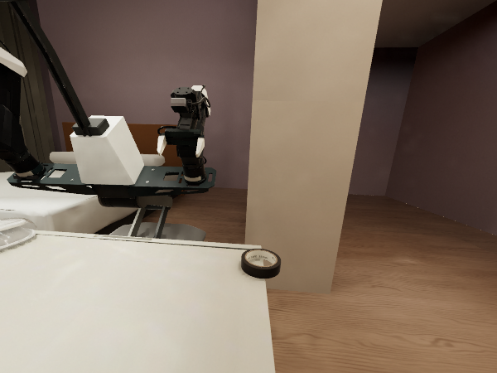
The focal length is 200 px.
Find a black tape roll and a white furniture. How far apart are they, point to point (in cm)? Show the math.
Black tape roll: at (262, 255), depth: about 34.4 cm
White furniture: at (185, 243), depth: about 39.2 cm
Offset across the image: about 14.1 cm
Depth offset = 39.2 - 34.4 = 4.8 cm
Distance = sqrt(offset across the image^2 + depth offset^2) = sqrt(14.1^2 + 4.8^2) = 14.9 cm
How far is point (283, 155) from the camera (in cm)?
99.7
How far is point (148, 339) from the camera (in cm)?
19.7
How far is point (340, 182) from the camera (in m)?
1.003
